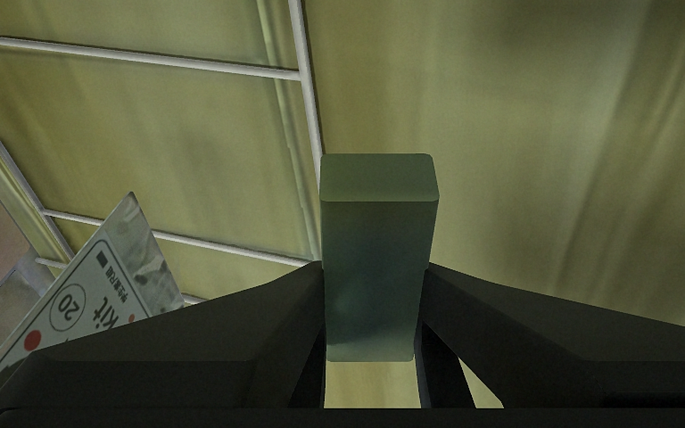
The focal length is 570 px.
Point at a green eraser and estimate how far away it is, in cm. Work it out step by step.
Position in the image: (392, 226)
Edge pixels: (322, 257), (429, 257)
Size in the image = 429 - 322 = 107 px
Real size: about 1.9 cm
Depth = focal length * real size / size in the image = 570 * 1.9 / 107 = 10.1 cm
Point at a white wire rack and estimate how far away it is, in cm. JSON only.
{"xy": [296, 15], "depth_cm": 20.2}
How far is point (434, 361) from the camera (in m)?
0.103
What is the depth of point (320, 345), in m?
0.105
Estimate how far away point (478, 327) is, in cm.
6.8
